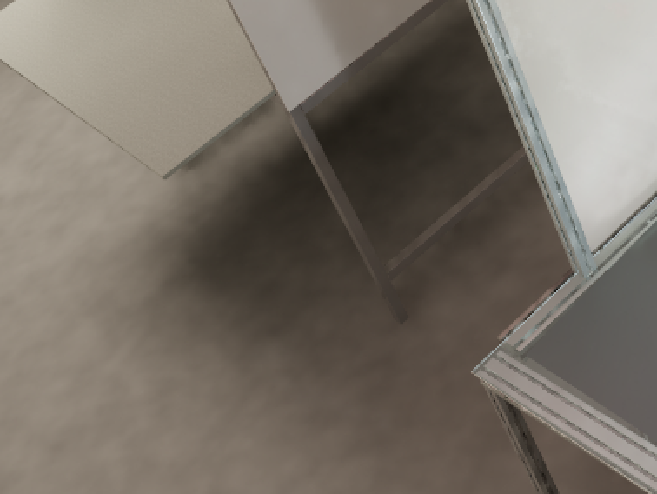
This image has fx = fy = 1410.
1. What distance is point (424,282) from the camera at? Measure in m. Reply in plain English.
It's roughly 3.74 meters from the lens.
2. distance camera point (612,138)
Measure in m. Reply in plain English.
I'd estimate 2.37 meters.
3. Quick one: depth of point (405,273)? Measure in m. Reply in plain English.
It's roughly 3.79 meters from the lens.
